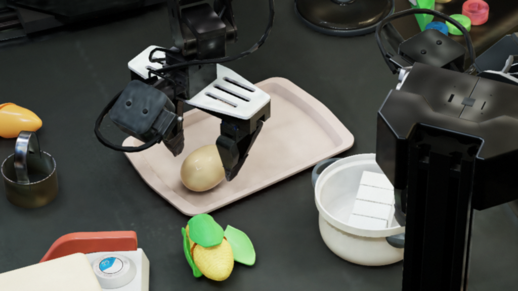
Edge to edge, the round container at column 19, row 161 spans 6 centimetres.
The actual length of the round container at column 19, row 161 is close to 8 centimetres.
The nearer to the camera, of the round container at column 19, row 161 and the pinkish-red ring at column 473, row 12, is the round container.
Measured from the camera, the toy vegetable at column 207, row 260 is 151 centimetres away.
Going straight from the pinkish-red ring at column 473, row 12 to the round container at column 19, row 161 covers 84 centimetres.
